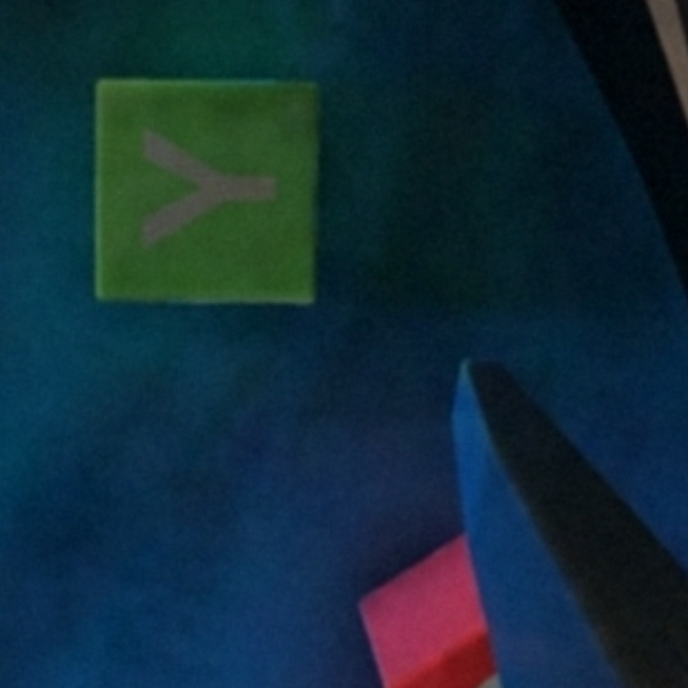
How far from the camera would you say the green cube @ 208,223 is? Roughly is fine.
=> About 15 centimeters
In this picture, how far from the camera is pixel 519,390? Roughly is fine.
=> About 13 centimeters
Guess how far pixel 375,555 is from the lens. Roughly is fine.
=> About 19 centimeters
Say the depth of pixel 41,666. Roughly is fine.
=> About 19 centimeters
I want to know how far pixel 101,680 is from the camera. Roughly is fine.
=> About 19 centimeters
